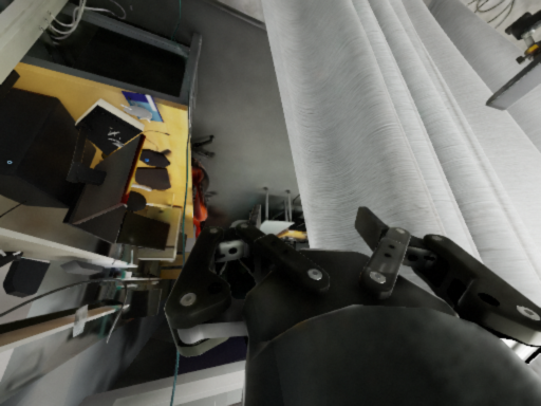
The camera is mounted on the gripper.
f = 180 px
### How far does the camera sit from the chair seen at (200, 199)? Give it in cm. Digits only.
189.1

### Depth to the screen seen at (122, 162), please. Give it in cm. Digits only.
89.1

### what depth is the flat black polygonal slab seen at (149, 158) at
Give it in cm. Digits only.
139.0

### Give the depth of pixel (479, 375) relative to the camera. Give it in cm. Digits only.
2.9

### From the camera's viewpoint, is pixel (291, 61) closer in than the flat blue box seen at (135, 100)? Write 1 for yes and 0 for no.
1

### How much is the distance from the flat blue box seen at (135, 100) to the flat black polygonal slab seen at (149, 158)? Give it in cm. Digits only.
51.7

